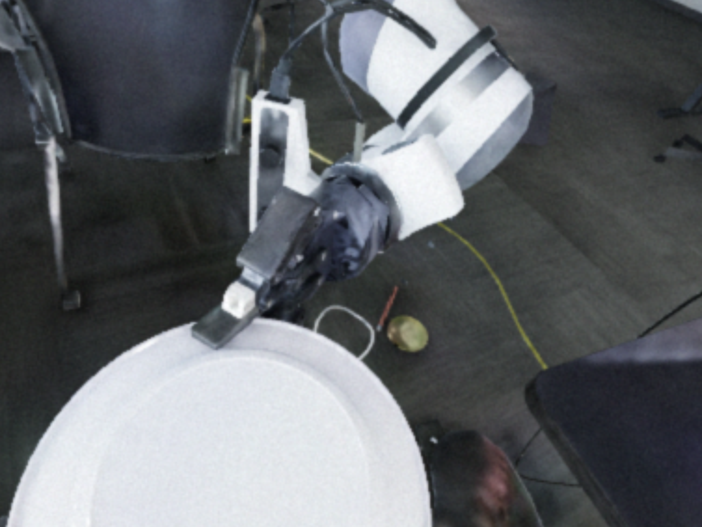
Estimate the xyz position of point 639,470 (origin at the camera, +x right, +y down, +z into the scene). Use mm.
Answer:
(193, 139, 300)

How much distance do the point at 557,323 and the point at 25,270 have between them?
64.38 inches

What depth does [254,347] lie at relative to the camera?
0.819 feet

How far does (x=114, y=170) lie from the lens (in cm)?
150.0

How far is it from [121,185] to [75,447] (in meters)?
1.47

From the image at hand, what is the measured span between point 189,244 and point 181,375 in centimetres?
120.9

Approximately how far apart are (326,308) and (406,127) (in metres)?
0.97

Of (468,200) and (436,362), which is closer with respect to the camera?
(436,362)

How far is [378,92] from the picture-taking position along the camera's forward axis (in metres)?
0.37

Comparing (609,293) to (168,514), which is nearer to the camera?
(168,514)

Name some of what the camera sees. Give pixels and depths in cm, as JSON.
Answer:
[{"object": "small olive-green disc", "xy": [403, 330], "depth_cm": 130.9}, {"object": "side chair", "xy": [149, 60], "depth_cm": 75.1}]

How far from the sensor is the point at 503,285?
5.132ft

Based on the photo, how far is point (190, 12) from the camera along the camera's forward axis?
28.92 inches

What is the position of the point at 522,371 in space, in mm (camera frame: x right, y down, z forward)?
(510, 323, 1324)

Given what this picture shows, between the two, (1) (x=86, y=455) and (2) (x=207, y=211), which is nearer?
(1) (x=86, y=455)

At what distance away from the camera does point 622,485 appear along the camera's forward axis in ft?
0.95

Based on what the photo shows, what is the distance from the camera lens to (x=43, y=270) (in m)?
1.16

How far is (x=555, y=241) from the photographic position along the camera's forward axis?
5.986ft
